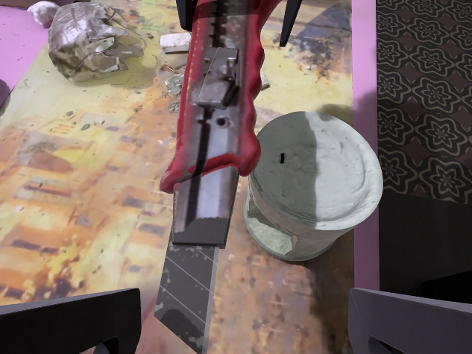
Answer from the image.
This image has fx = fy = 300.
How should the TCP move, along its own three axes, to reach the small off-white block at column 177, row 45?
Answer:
3.0 inches left; 6.2 inches up; 9.7 inches forward.
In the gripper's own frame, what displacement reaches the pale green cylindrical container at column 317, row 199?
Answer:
1.6 inches right; 0.7 inches up; 3.6 inches forward.
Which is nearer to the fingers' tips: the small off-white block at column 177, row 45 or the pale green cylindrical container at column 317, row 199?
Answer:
The pale green cylindrical container.
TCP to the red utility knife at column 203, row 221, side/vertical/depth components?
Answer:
0.6 inches left; 0.8 inches up; 0.9 inches forward.
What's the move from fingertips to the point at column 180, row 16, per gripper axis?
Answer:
1.3 inches left; 4.5 inches up; 3.0 inches forward.
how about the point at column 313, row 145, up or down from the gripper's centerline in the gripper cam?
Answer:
Up.
